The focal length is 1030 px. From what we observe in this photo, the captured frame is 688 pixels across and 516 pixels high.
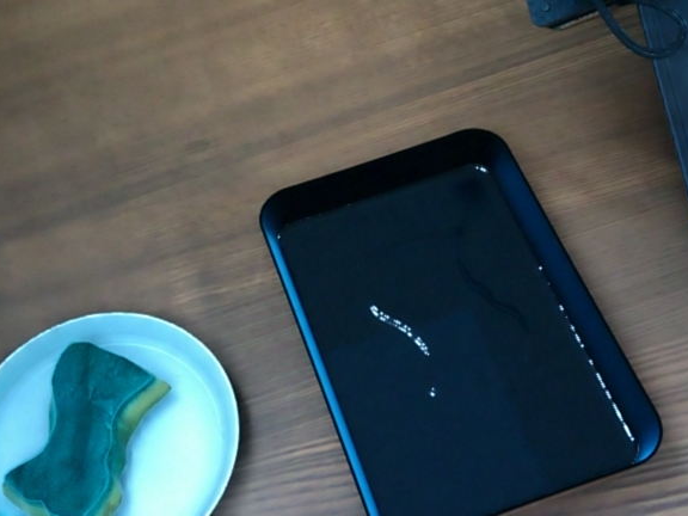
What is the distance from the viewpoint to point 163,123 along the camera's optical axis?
83.0cm

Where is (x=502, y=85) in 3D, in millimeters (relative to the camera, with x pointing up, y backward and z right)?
(137, -825, 125)

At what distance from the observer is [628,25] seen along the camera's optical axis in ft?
2.781

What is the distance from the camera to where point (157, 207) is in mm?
787

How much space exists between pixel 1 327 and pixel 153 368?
0.408ft

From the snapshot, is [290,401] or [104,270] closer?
[290,401]

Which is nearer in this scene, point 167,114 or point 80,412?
point 80,412

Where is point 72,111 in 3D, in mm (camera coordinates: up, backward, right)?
(121, -844, -225)

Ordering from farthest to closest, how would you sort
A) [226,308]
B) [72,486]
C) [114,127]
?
[114,127] → [226,308] → [72,486]

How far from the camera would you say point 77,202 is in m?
0.795

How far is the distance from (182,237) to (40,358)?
0.454ft

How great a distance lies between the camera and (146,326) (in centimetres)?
71.2

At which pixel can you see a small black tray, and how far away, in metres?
(450, 312), 0.708 metres

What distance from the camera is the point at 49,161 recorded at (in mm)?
818

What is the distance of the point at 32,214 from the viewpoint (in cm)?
79.2

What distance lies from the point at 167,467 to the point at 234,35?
0.387 metres

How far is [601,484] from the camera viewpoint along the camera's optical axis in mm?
652

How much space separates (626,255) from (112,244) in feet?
1.231
